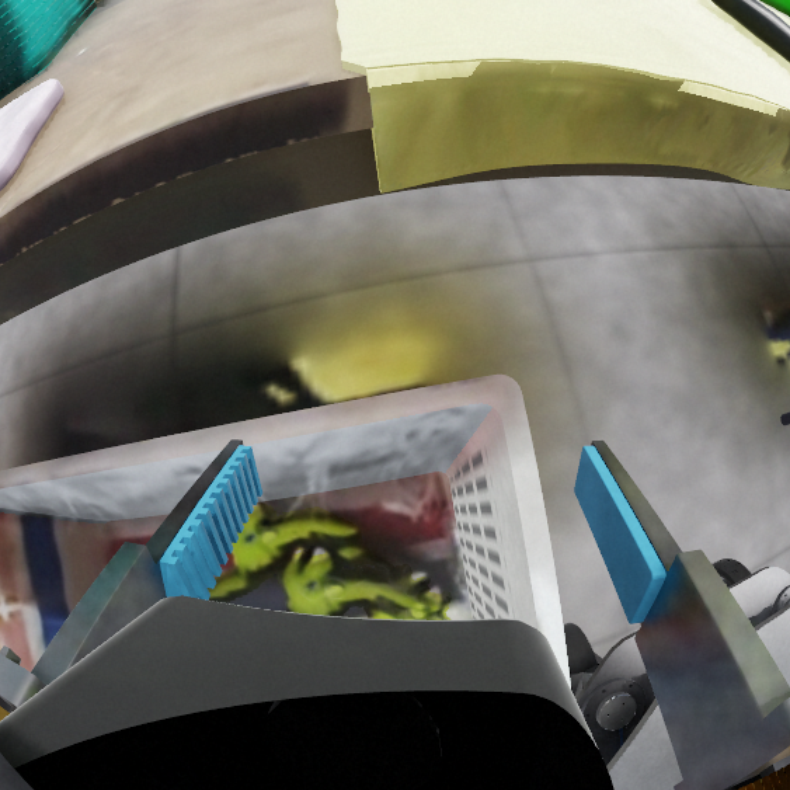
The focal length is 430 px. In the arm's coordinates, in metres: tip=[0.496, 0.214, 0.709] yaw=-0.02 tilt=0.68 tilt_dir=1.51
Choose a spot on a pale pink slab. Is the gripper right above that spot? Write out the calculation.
Pale pink slab: pixel (31, 139)
Where the gripper would land: (418, 500)
Error right in the image: about -0.144 m
Error up in the image: about 0.103 m
Image right, in the arm's axes = (cos(yaw), sin(yaw)) = (cos(-0.02), sin(-0.02)) = (1.000, -0.020)
Image up, in the arm's axes = (-sin(yaw), cos(yaw)) = (0.020, 1.000)
Move = error right * image right + error up * image up = -0.144 * (1.000, -0.020) + 0.103 * (0.020, 1.000) = (-0.142, 0.106) m
Target = tip + move = (0.496, 0.214) + (-0.142, 0.106) = (0.354, 0.320) m
Distance to move = sqrt((-0.142)^2 + 0.106^2) = 0.177 m
Lined up (within 0.02 m)? 0.177 >= 0.02, so no
